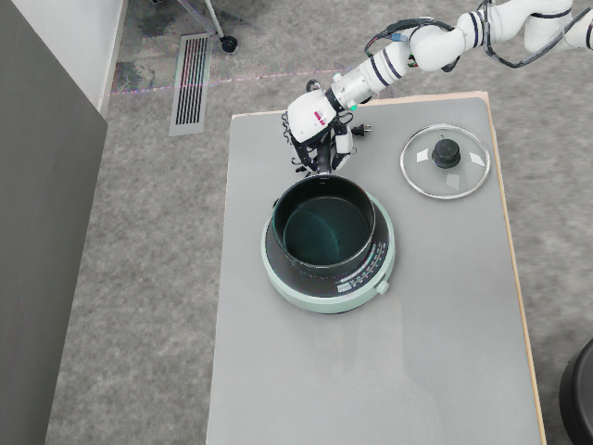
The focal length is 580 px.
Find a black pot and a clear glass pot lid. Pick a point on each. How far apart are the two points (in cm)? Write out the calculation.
Black pot: at (304, 222), depth ≈ 117.4 cm
Clear glass pot lid: at (441, 174), depth ≈ 124.6 cm
Difference in the image plane ≈ 31.2 cm
Depth difference = 124.6 − 117.4 = 7.2 cm
Straight-line distance = √(difference in the image plane² + depth difference²) = √(31.2² + 7.2²) = 32.0 cm
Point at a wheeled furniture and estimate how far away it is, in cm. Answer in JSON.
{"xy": [227, 42], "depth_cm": 253.3}
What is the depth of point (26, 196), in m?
1.88
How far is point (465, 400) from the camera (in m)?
1.05
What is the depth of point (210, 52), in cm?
259.9
